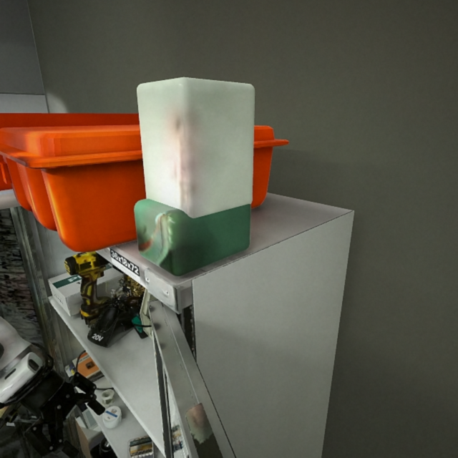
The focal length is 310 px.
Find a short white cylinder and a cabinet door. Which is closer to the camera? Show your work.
Short white cylinder: pixel (112, 414), depth ≈ 100.2 cm
Cabinet door: pixel (205, 437), depth ≈ 22.0 cm
Depths: 22.0 < 100.2
Answer: cabinet door
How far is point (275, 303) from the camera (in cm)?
50.3
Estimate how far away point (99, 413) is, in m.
0.681
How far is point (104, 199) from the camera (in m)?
0.412
